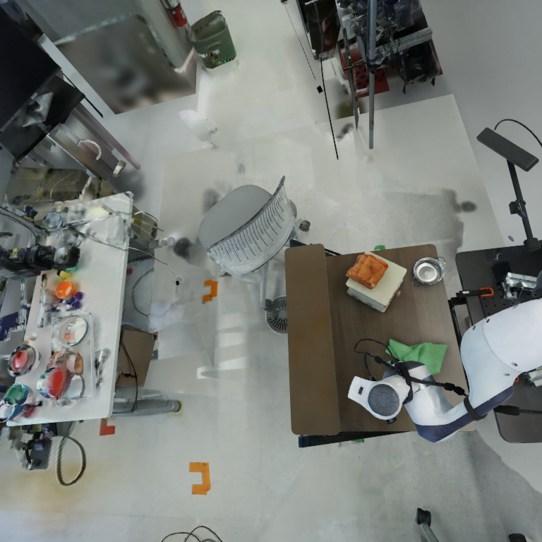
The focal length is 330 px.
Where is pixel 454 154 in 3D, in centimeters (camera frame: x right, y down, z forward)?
(117.6, -75.0, 211.1)

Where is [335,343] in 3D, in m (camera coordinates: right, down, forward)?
(0.233, 0.261, 1.186)

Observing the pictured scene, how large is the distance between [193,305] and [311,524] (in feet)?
4.442

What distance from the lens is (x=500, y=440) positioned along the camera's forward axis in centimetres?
153.3

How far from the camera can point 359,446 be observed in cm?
166.0

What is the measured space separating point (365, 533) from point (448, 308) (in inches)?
46.41

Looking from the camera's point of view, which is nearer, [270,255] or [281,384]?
[270,255]

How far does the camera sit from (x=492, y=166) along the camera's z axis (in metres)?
2.018

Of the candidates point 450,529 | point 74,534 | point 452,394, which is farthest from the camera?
point 74,534

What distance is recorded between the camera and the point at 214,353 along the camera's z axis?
6.631 ft

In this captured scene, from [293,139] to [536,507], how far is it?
247.3 cm

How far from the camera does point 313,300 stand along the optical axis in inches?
44.52

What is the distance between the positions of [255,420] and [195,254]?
1.154m

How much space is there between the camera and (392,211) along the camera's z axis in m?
2.073

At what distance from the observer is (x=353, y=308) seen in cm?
121.3

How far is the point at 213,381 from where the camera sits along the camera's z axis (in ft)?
6.428

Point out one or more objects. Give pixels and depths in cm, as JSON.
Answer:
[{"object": "orange-brown block", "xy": [368, 265], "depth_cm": 108.6}, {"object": "silver pot", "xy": [424, 267], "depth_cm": 119.8}]

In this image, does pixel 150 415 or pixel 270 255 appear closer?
pixel 270 255
